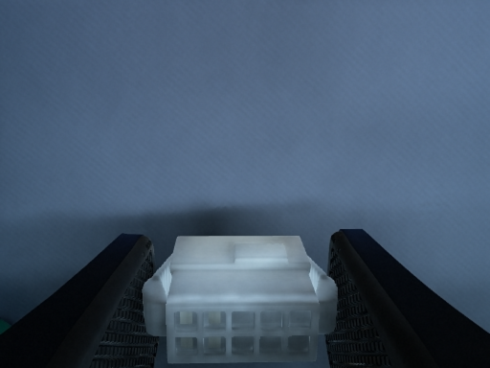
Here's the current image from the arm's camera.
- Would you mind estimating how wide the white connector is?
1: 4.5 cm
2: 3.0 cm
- 2
